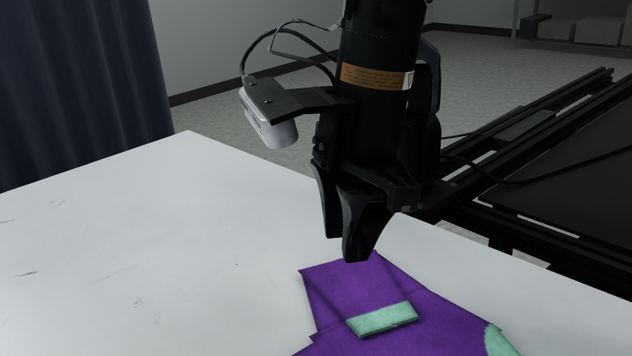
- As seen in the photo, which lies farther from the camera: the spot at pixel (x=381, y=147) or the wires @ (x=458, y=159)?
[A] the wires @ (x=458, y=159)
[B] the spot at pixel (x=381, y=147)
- [A] the wires @ (x=458, y=159)
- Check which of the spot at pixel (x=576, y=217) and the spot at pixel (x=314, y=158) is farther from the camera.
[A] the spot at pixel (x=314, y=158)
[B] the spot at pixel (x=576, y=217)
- [B] the spot at pixel (x=576, y=217)
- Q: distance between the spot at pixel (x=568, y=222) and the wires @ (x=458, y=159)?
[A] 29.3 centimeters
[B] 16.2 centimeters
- [B] 16.2 centimeters
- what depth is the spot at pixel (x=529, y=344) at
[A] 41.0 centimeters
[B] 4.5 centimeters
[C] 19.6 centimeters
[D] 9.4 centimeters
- [A] 41.0 centimeters
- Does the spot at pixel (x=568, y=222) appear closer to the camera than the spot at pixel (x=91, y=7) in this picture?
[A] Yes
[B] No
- [A] Yes
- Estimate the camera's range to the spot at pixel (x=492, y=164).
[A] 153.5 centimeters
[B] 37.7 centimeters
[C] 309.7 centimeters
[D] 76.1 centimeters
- [D] 76.1 centimeters
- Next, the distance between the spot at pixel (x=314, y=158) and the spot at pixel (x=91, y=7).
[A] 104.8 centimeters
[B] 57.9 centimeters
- [A] 104.8 centimeters
